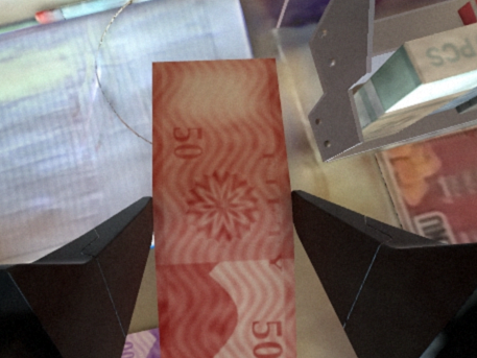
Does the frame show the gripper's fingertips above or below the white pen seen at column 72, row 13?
below

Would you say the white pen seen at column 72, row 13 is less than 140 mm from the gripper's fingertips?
no

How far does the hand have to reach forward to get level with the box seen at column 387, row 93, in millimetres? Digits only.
42

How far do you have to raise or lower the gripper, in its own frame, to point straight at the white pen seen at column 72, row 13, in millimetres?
up: 95

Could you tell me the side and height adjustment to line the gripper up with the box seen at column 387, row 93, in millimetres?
right: 96 and up: 44

